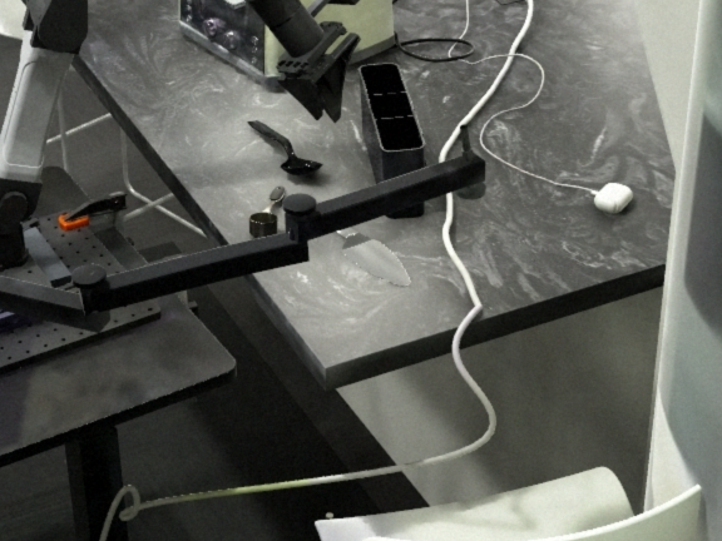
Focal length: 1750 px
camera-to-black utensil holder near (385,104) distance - 2.53 meters.
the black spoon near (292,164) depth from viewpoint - 2.56 meters.
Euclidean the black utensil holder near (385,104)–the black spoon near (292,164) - 0.16 meters.
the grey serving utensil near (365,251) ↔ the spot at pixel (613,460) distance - 0.58 meters.
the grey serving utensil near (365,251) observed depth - 2.37 meters.
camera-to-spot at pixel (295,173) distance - 2.52 meters.
